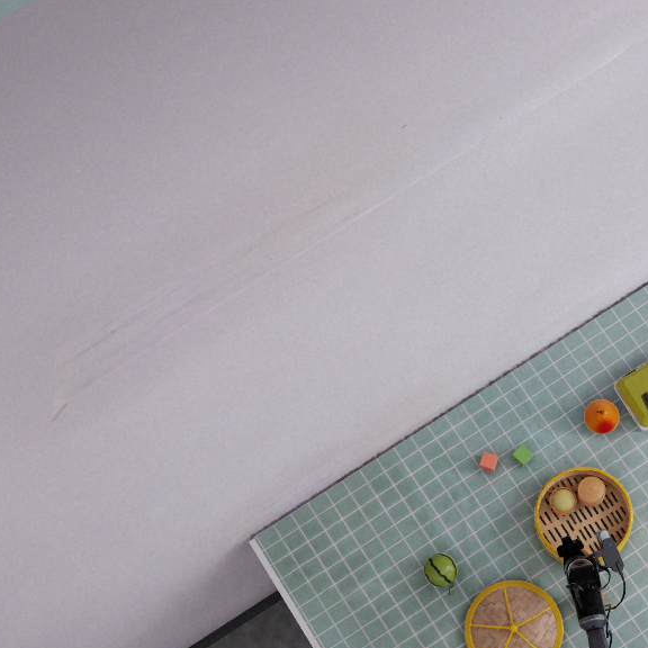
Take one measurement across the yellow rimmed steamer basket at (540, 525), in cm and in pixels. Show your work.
True span ≈ 21.8 cm
Edge pixels: (534, 522), (631, 503)
Apparent span = √((631 − 534)² + (522 − 503)²) = 99 px
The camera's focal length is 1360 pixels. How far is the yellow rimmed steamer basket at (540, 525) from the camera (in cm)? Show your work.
Distance = focal length × true span / apparent span = 1360 × 21.8 / 99 = 299.5 cm
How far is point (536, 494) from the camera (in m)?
3.108
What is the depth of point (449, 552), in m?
3.090
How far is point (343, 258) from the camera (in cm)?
211.5
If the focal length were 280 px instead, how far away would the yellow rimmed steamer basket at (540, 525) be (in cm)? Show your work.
Distance = focal length × true span / apparent span = 280 × 21.8 / 99 = 61.7 cm
